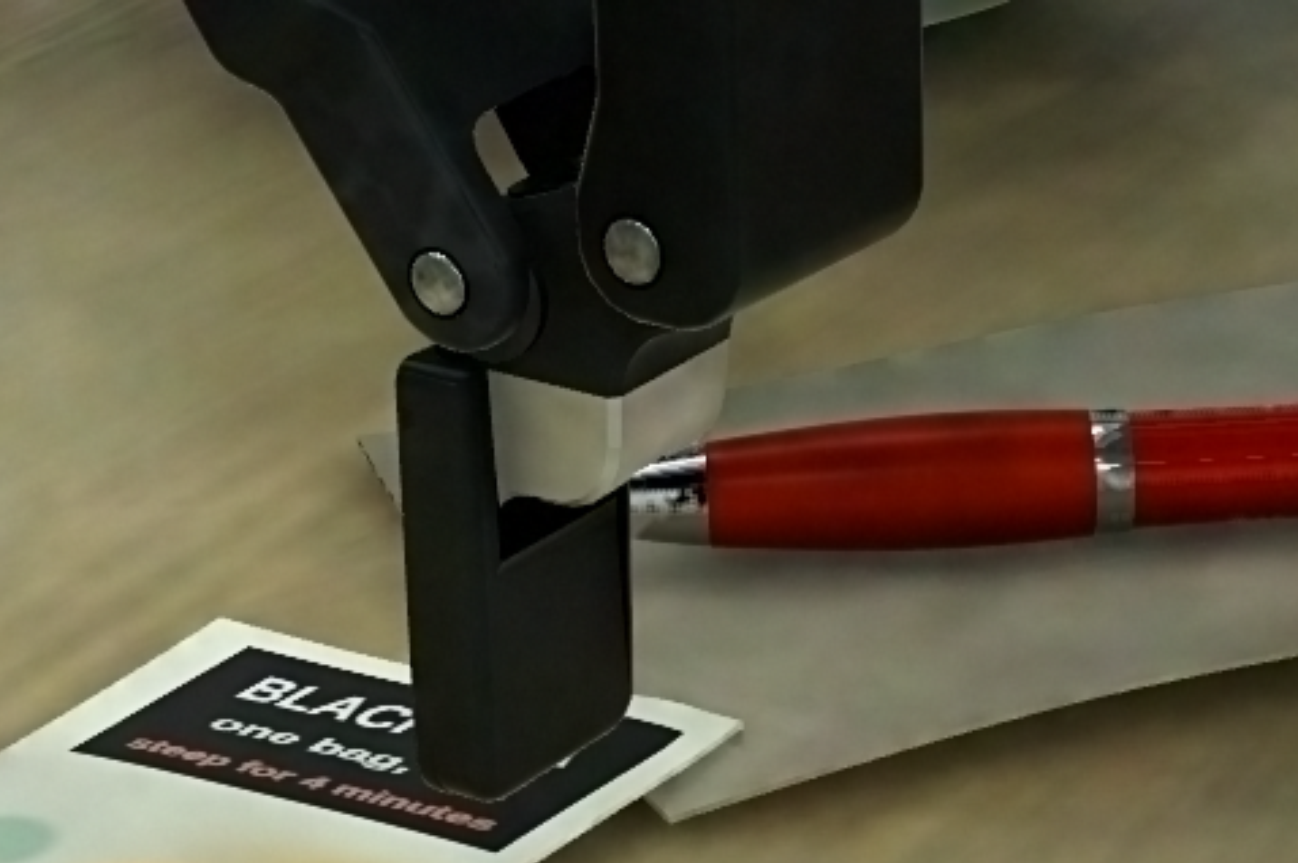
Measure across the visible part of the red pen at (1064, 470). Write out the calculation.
True size ~ 1.2 cm
Edge pixels: (1061, 409), (1069, 539)
Apparent size = sqrt((1069 - 1061)**2 + (539 - 409)**2) = 130 px
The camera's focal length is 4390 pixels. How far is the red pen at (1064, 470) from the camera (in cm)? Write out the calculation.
Distance from the camera = focal length * true size / apparent size = 4390 * 1.2 / 130 = 40.5 cm
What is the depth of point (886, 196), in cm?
32.6
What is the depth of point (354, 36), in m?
0.324
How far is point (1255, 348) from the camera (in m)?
0.469
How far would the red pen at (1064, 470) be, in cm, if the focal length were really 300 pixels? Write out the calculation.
Distance from the camera = focal length * true size / apparent size = 300 * 1.2 / 130 = 2.8 cm
